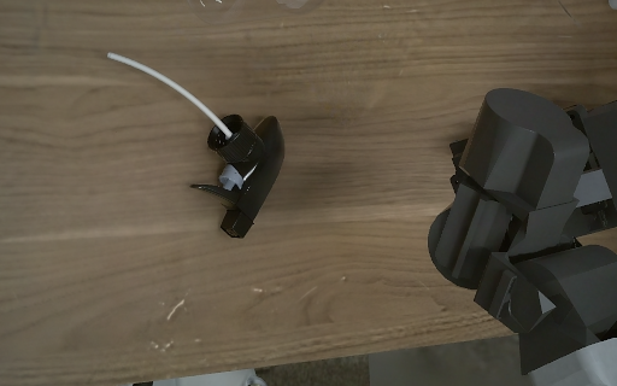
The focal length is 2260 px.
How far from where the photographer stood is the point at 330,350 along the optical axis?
1727mm

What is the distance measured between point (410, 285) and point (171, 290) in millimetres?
251

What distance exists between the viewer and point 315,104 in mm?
1726

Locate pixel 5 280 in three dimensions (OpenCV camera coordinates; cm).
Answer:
(-20.3, 5.9, 151.4)

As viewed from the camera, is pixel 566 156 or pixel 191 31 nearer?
pixel 566 156

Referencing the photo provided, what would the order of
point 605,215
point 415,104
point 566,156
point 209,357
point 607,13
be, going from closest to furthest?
1. point 566,156
2. point 605,215
3. point 209,357
4. point 415,104
5. point 607,13

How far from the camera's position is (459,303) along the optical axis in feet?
6.014

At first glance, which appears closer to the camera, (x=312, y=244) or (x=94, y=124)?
(x=94, y=124)

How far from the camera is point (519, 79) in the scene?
189.7 centimetres

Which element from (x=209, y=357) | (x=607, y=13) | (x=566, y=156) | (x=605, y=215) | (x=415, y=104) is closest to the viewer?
(x=566, y=156)

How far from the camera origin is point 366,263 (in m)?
1.759

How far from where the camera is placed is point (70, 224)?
1555 millimetres

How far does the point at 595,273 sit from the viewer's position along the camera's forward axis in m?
1.389

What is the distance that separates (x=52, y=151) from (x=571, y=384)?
15.97 inches

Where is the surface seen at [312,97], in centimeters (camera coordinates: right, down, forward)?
(0.3, -7.3, 172.4)

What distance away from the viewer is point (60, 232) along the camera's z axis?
1.549m

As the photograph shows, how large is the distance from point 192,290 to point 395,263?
216mm

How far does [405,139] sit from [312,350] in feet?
0.643

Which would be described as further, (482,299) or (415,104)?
(415,104)

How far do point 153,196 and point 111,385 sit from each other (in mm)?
139

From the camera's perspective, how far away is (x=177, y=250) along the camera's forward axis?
1622mm

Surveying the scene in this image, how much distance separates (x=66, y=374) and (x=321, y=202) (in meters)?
0.277

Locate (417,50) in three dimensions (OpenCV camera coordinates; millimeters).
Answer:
(87, -114, 1810)
